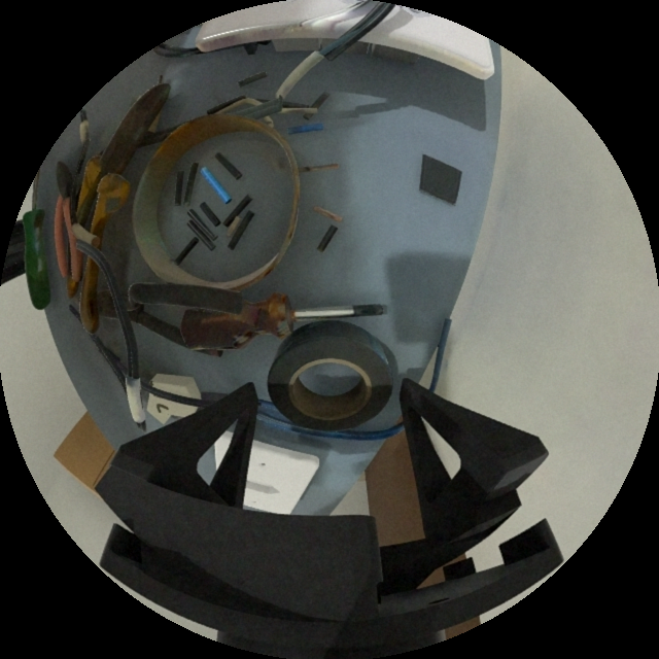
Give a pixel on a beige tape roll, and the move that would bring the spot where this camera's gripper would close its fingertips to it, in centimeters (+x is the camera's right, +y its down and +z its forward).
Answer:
(209, 124), offset (-5.0, -11.8, -5.5)

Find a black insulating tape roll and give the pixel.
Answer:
(284,385)

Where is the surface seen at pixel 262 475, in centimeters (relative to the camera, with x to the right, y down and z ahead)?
(-5.4, 11.7, 15.3)

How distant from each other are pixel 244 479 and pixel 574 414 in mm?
311

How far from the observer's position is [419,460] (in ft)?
0.276

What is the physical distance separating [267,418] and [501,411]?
1.046 ft

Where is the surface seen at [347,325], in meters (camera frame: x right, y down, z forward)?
(0.009, -0.002, 0.110)

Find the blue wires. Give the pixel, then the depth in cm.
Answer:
(334, 436), 14.9 cm

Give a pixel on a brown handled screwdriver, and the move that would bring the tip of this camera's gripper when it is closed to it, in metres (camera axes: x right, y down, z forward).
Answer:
(227, 336), offset (-0.043, -0.029, -0.024)

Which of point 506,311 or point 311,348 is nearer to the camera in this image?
point 311,348

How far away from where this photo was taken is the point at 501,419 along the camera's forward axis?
0.247 m

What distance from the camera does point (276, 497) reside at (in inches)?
6.66

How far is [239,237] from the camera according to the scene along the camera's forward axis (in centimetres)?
9.3

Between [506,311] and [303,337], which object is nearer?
[303,337]

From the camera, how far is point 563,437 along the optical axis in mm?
137

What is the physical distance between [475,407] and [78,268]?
48.7 centimetres

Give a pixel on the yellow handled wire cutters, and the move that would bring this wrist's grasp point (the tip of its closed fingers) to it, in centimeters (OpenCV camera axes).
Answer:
(110, 202), offset (-10.9, -9.5, -5.1)

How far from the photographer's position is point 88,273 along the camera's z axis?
7.6cm

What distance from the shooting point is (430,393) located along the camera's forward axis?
8.5 centimetres

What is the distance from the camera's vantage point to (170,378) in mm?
128

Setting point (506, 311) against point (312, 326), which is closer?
point (312, 326)

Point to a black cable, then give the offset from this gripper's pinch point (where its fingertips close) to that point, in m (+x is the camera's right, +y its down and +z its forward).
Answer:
[114,288], offset (-0.074, -0.046, -0.060)

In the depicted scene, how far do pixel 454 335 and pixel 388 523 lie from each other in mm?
987
